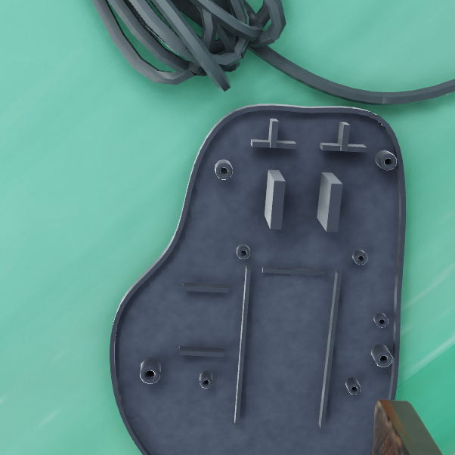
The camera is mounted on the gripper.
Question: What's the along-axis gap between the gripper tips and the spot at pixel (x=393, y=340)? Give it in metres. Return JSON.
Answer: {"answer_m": 0.02}

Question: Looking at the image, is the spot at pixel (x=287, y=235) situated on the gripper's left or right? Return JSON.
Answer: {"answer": "right"}

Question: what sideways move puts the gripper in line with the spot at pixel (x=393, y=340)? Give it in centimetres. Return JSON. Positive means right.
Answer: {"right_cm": 6}

